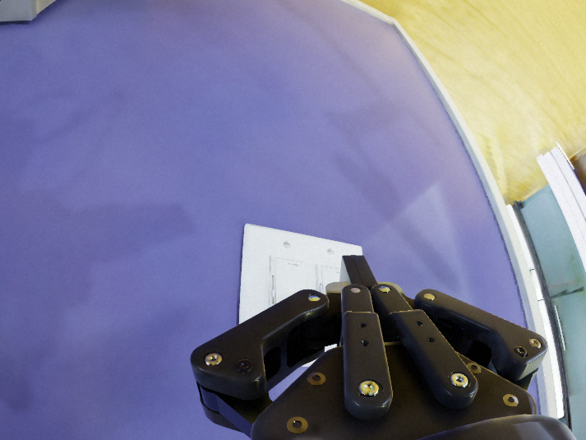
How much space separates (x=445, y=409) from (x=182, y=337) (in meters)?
0.200

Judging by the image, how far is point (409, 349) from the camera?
0.275 feet

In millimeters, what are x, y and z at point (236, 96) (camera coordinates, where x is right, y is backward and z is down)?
(-75, -385, -164)

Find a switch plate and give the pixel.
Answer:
(262, 286)

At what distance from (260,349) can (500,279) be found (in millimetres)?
491

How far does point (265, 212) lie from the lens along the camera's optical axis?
1.000ft

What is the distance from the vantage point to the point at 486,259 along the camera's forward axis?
0.431 m

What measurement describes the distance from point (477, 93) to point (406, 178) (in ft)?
4.399

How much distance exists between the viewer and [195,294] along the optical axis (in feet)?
0.774

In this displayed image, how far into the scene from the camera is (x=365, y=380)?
68 mm

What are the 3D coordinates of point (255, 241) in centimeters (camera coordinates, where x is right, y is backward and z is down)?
(-3.4, -27.7, 1.9)

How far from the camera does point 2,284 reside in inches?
6.62

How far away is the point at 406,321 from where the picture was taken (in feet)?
0.300

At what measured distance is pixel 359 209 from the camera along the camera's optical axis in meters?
0.362

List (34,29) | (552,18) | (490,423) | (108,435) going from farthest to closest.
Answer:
(552,18)
(34,29)
(108,435)
(490,423)

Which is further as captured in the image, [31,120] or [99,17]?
[99,17]

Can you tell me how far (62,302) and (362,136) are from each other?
42.8 cm
